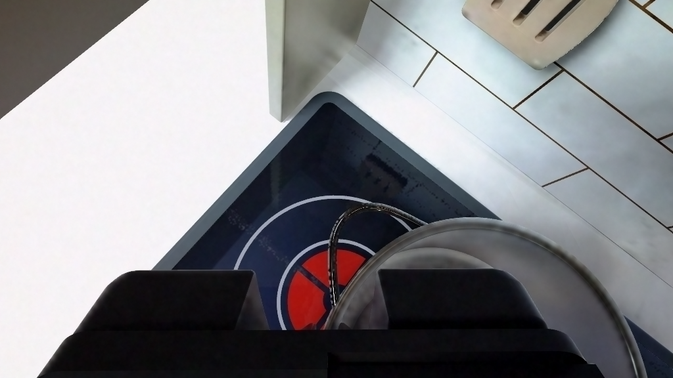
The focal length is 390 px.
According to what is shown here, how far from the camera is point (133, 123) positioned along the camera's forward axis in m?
0.208

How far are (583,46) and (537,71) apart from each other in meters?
0.023

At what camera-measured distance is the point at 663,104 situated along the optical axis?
0.151 meters

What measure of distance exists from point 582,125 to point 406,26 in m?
0.098

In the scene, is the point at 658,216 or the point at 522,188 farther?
the point at 522,188

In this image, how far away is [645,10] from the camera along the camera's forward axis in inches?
5.17

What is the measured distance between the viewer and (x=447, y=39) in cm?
19.4

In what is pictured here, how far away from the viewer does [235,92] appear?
0.726 feet

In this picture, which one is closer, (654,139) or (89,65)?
(654,139)

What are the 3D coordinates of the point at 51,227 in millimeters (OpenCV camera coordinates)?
(-138, 19, 189)

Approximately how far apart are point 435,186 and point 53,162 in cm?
20.0

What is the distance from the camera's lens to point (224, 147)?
0.212 metres

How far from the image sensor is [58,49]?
30.86 inches

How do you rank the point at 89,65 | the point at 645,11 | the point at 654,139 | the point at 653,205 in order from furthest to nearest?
1. the point at 89,65
2. the point at 653,205
3. the point at 654,139
4. the point at 645,11

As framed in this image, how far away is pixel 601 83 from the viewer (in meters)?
0.161

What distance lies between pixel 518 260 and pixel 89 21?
0.950 metres

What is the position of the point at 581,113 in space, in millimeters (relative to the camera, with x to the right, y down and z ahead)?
(112, -34, 178)

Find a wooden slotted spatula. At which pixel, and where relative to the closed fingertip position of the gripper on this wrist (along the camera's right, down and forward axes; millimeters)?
(506, 23), offset (66, -119, -18)
